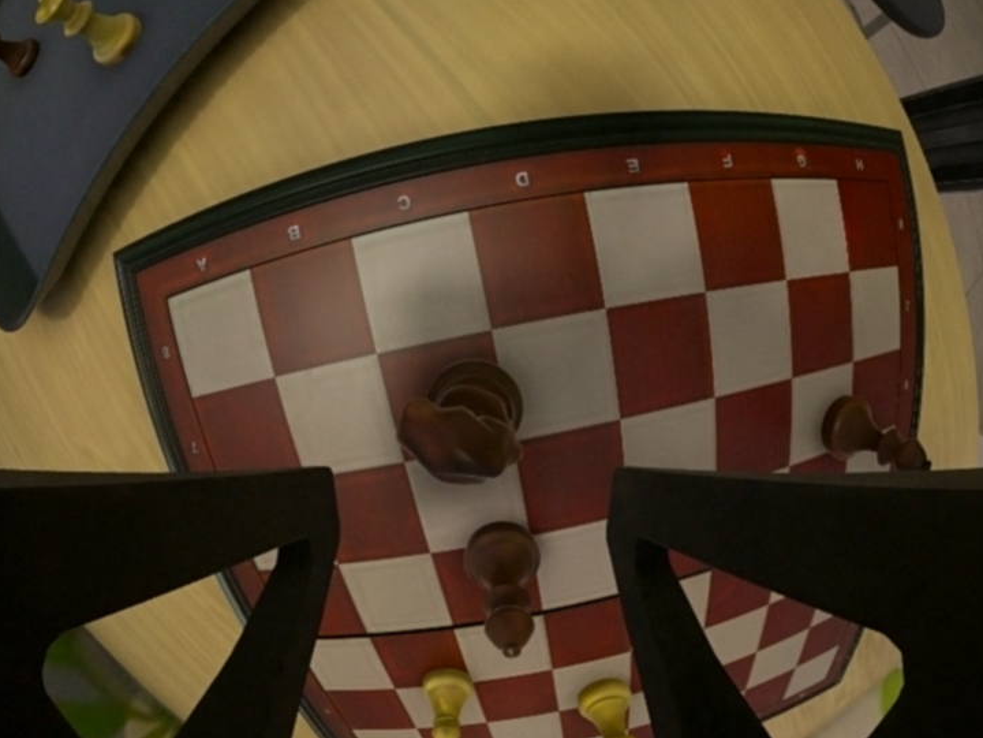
In the photo, the yellow pawn is found to the left of the gripper.
Along the gripper's pointing direction, the yellow pawn lies ahead of the fingertips by 5.1 cm.
With the gripper as reference, the surface at (x=963, y=334) sits to the right.
Relative to my fingers, the surface at (x=317, y=376) is on my left.
Going by the hand-eye camera, the hand must shift toward the surface at (x=511, y=178) up.
The remaining forward travel before the fingers are even with the surface at (x=317, y=376) is 6.1 cm.
